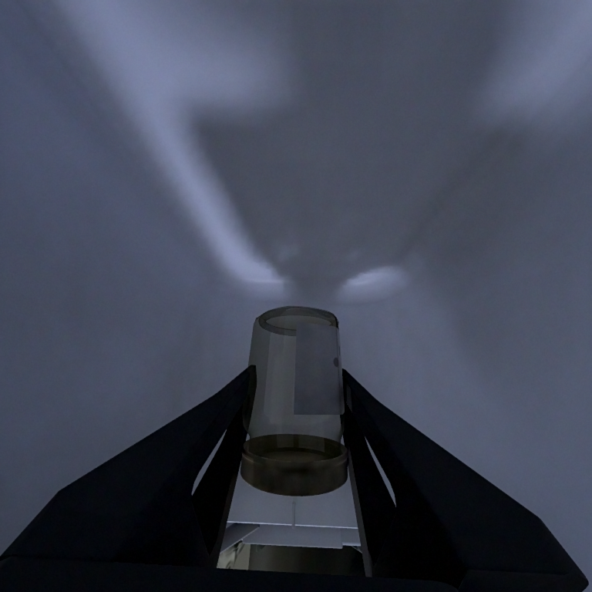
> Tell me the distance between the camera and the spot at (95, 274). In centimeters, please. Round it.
6 centimeters
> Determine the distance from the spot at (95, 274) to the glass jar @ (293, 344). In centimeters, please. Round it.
7 centimeters
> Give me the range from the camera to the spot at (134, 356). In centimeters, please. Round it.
8 centimeters
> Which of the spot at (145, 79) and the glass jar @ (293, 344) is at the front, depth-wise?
the spot at (145, 79)
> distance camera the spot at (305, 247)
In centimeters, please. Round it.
11 centimeters
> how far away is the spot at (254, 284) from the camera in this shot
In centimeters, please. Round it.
15 centimeters
